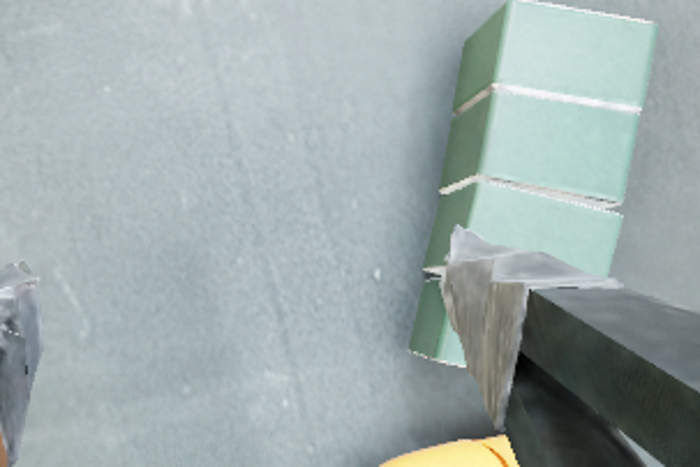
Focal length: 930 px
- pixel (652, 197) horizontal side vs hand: right
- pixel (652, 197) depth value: 265 mm
